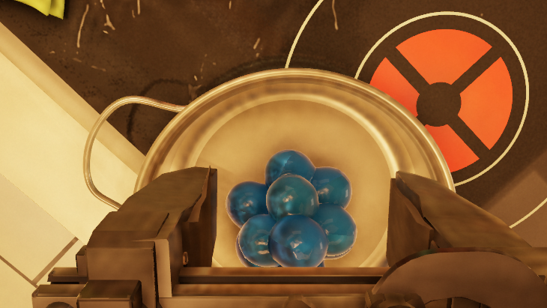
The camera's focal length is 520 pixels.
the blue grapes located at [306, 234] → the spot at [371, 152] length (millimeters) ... 45
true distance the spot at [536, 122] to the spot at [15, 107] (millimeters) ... 181
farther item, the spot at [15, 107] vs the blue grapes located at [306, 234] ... spot at [15, 107]
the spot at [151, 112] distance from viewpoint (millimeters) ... 177
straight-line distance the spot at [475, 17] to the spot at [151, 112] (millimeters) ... 112
